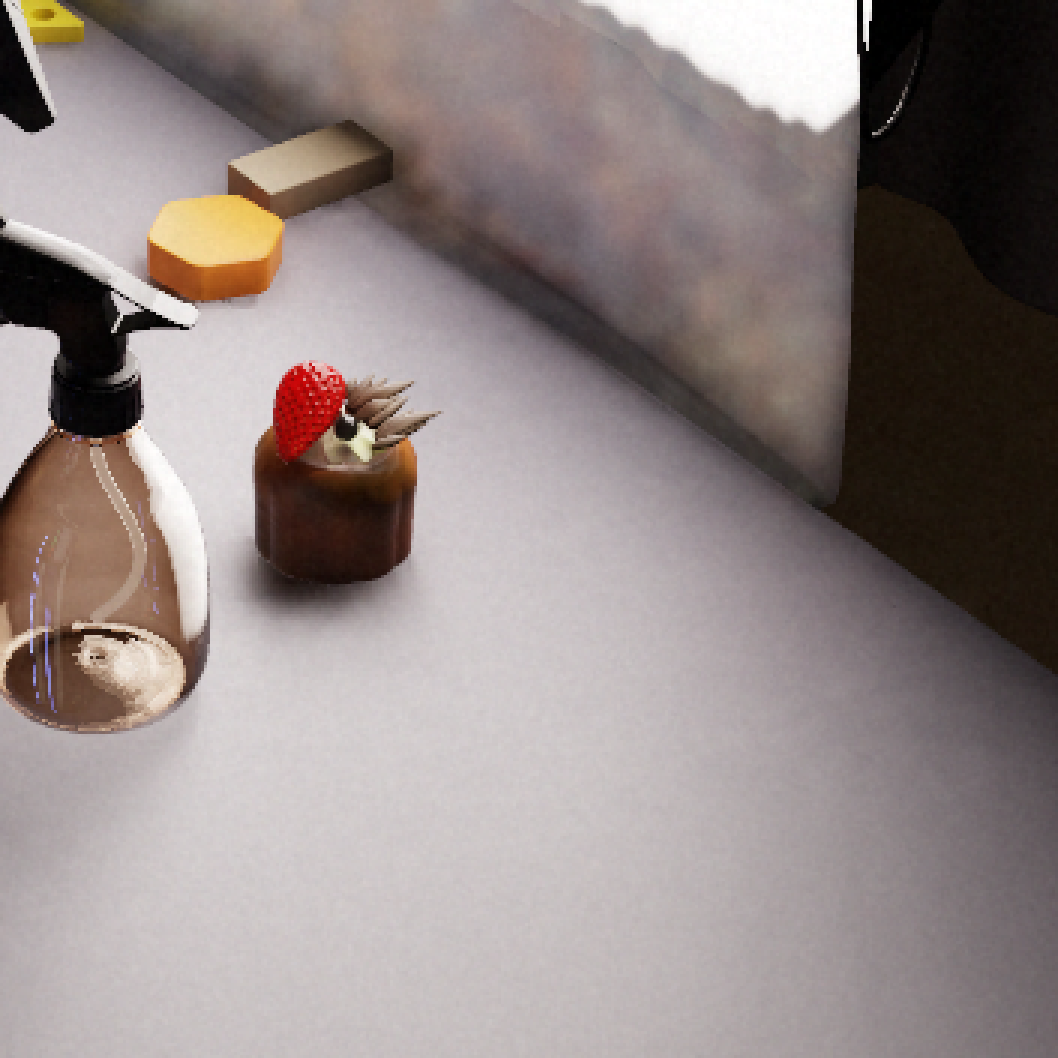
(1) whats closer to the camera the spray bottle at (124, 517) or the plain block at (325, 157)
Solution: The spray bottle.
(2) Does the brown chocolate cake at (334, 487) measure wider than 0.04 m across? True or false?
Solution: True.
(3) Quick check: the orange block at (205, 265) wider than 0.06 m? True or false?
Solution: False.
